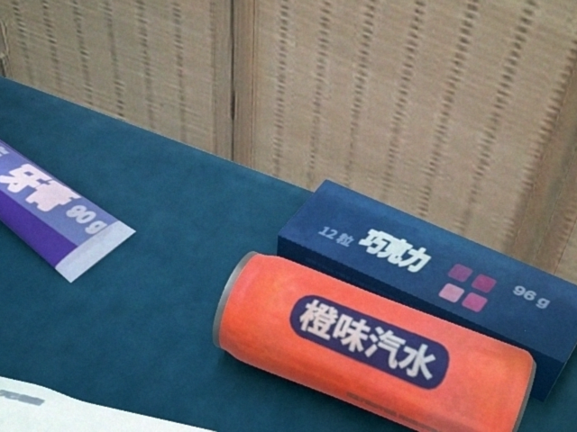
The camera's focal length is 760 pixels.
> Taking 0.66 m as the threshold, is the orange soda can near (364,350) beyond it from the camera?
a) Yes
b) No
b) No
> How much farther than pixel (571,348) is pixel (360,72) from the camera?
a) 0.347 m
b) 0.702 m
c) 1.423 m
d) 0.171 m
b) 0.702 m
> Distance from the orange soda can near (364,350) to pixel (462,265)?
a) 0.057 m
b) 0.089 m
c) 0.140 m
b) 0.089 m
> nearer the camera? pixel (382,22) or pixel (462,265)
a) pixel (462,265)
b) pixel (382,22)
a) pixel (462,265)
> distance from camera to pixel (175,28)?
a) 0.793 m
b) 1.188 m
b) 1.188 m
